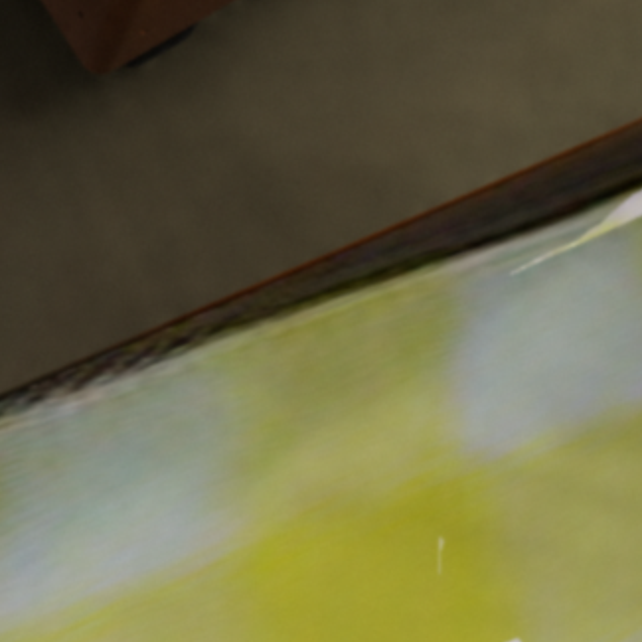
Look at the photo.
camera proximity the point at (x=48, y=581) vs the point at (x=556, y=184): point at (x=48, y=581)
closer: the point at (x=228, y=366) or the point at (x=188, y=42): point at (x=228, y=366)
the point at (x=289, y=496) z-depth (inches): 7
